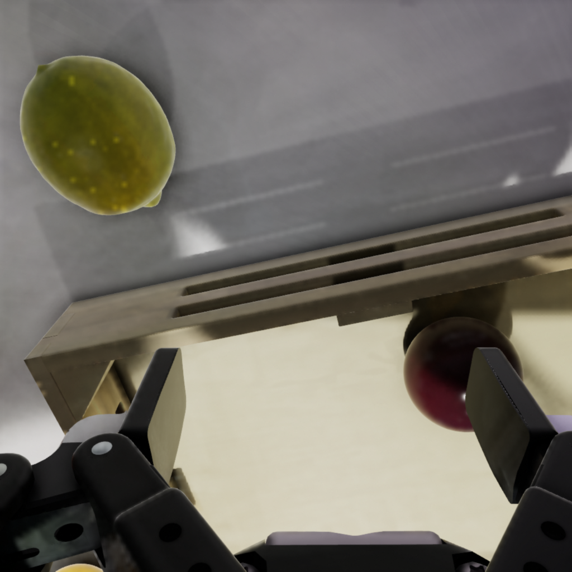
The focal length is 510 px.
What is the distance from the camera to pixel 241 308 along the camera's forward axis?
20.8 cm

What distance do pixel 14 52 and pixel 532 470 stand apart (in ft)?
0.780

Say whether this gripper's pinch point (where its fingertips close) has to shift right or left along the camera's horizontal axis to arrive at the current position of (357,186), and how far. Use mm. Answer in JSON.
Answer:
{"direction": "right", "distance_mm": 21}

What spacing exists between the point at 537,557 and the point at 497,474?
2.07 inches

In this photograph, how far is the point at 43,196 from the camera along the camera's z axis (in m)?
0.236

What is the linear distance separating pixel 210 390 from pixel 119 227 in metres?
0.101

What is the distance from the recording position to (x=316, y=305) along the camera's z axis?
20.0 cm

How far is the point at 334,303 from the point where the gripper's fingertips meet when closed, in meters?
0.044

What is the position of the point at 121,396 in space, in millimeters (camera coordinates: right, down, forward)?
(-89, 60, 274)

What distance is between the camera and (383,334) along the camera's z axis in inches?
10.30

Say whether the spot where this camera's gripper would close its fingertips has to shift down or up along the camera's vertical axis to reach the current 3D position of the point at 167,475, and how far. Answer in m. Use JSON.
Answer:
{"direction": "down", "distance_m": 0.025}

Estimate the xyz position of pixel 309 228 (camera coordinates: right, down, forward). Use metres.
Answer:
(0.011, -0.027, 0.242)

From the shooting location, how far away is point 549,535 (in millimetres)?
78

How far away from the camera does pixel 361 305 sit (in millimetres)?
200

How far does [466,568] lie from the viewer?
0.082 m

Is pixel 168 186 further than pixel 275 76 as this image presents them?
Yes

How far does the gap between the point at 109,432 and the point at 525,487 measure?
9.5 centimetres

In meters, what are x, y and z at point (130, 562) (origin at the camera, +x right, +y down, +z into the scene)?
(-0.024, 0.043, 0.079)

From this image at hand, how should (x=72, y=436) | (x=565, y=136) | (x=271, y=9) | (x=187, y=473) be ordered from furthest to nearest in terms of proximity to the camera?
(x=187, y=473)
(x=565, y=136)
(x=271, y=9)
(x=72, y=436)

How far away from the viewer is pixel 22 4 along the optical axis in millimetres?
202

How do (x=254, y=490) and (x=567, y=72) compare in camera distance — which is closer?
(x=567, y=72)

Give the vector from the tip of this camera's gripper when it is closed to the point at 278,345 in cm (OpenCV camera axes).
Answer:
(-1.6, 1.0, 10.6)

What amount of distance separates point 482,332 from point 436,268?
0.155ft

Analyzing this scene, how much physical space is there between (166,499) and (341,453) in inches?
8.97

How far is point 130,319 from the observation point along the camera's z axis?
22.3 centimetres

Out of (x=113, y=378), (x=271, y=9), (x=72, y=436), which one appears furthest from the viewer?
(x=113, y=378)

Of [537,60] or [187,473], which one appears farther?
[187,473]
